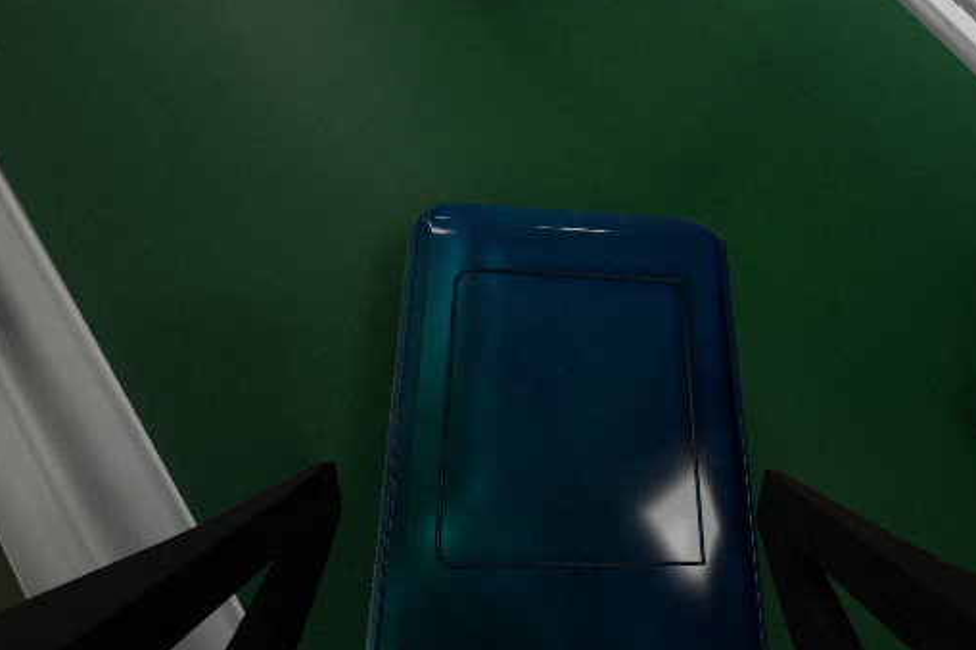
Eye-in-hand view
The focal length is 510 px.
fingertip move to the spot at pixel column 668, row 259: Right by 32 millimeters, up by 37 millimeters and forward by 45 millimeters.
fingertip advance needed to reach the spot at pixel column 480, row 209: 50 millimeters.
the spot at pixel column 480, row 209 alignment move from the gripper's centerline: Left by 19 millimeters and up by 50 millimeters.
